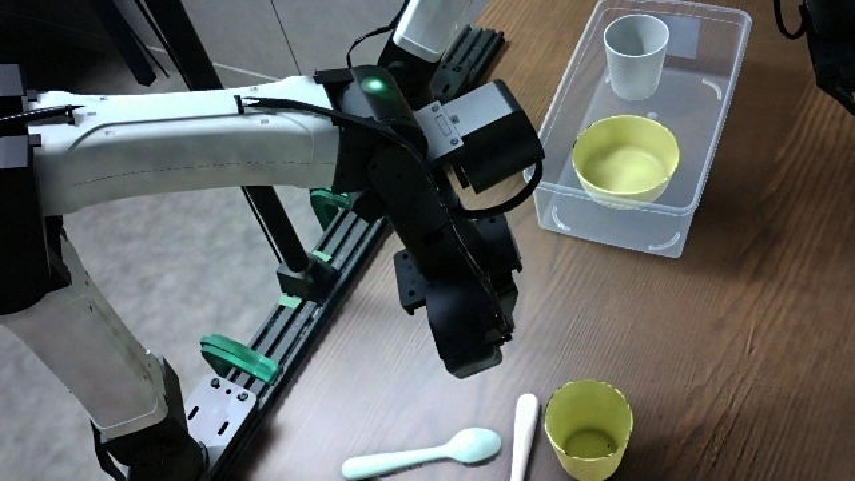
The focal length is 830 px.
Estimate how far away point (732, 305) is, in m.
0.86
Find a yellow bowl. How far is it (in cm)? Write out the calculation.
Position in the image: (616, 148)
Opposite edges: (573, 146), (677, 166)
Apparent span = sqrt((677 - 573)^2 + (166 - 146)^2) = 106 px
Real span: about 11.8 cm
Depth = focal length * real span / apparent span = 830 * 11.8 / 106 = 92.4 cm
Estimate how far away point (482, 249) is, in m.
0.66
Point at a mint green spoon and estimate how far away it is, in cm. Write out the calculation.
Position in the image: (476, 437)
Opposite edges: (342, 471), (500, 439)
Apparent span = sqrt((500 - 342)^2 + (471 - 439)^2) = 161 px
Real span: about 15.9 cm
Depth = focal length * real span / apparent span = 830 * 15.9 / 161 = 82.0 cm
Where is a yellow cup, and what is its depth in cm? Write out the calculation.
Position in the image: (583, 420)
Opposite edges: (569, 382), (613, 471)
Apparent span = sqrt((613 - 569)^2 + (471 - 382)^2) = 99 px
Real span: about 8.9 cm
Depth = focal length * real span / apparent span = 830 * 8.9 / 99 = 74.6 cm
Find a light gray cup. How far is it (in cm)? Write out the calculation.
Position in the image: (637, 32)
Opposite edges: (636, 15), (636, 100)
Apparent span = 100 - 15 = 85 px
Real span: about 10.3 cm
Depth = focal length * real span / apparent span = 830 * 10.3 / 85 = 100.6 cm
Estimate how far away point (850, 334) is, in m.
0.82
